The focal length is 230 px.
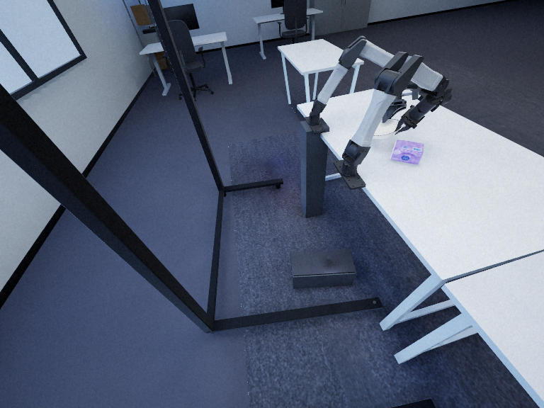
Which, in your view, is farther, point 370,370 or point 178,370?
point 178,370

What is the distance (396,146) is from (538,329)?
76.3 centimetres

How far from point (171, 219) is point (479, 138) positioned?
2.195 metres

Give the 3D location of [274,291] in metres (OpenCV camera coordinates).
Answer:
(0.016, 0.569, 1.464)

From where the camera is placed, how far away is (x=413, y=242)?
76.9 centimetres

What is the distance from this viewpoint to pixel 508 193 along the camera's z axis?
87.4 cm

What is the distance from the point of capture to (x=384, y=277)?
1.453 meters

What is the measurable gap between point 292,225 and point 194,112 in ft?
3.608

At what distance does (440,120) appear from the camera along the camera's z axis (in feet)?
4.246

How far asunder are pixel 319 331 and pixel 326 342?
0.205 ft

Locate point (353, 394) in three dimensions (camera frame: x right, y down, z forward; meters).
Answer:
(0.388, 0.911, 1.078)

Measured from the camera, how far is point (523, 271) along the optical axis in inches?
25.71

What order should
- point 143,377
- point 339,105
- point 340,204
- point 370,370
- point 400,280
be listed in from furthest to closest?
point 340,204 > point 339,105 > point 400,280 > point 143,377 > point 370,370

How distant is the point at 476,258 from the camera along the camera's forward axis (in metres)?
0.708

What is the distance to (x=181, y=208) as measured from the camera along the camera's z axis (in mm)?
2101

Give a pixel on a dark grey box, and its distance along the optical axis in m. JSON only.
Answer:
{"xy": [324, 268], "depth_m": 1.358}

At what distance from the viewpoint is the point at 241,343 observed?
127.7 centimetres

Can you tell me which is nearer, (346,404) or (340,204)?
(346,404)
